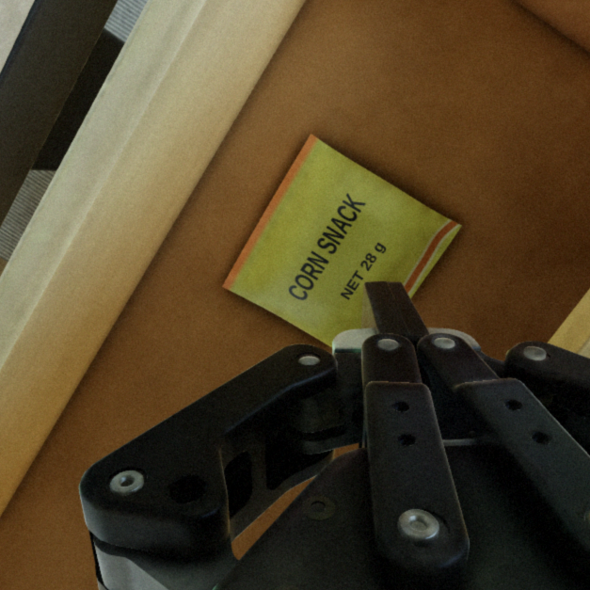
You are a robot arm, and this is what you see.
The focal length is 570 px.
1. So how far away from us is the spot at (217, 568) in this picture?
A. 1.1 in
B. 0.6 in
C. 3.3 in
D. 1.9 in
C. 3.3 in
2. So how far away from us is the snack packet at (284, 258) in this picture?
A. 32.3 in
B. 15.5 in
B. 15.5 in
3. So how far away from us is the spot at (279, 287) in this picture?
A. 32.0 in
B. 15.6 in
B. 15.6 in
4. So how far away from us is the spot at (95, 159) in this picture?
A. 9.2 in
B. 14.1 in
A. 9.2 in
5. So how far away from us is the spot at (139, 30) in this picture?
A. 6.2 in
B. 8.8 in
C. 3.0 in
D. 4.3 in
B. 8.8 in
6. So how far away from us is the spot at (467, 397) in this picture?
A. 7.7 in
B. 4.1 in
B. 4.1 in
